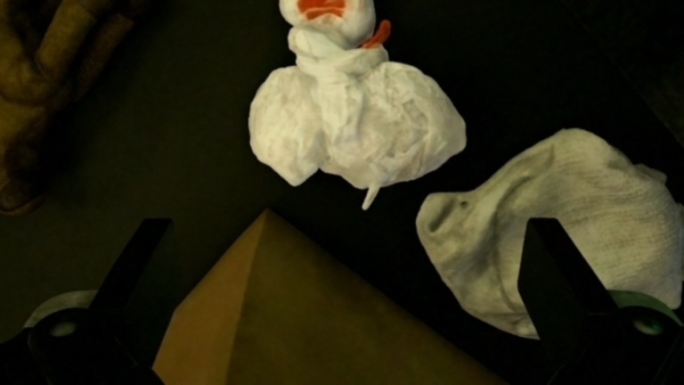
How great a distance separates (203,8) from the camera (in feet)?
1.421

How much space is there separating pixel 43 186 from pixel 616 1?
3.531ft

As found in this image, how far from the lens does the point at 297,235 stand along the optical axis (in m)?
0.504

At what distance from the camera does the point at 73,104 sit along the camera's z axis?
18.22 inches

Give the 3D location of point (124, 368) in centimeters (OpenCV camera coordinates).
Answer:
(-3.4, 2.8, 9.5)

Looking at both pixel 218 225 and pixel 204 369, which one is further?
pixel 218 225

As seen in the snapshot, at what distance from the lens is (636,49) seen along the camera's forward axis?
1.185 meters

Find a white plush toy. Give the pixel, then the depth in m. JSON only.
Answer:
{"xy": [367, 138], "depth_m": 0.404}

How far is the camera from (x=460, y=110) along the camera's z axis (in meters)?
0.470

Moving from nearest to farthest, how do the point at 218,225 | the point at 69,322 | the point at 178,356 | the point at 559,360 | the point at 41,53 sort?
the point at 69,322 → the point at 559,360 → the point at 41,53 → the point at 178,356 → the point at 218,225

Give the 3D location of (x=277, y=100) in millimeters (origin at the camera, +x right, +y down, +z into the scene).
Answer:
(-45, -65, 425)

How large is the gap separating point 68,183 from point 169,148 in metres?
0.091

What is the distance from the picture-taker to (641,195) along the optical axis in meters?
0.456

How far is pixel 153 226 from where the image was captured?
139 mm

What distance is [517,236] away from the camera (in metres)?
0.495

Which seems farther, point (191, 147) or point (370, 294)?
point (370, 294)

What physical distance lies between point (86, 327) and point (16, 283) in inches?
19.60

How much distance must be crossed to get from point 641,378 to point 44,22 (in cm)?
42.1
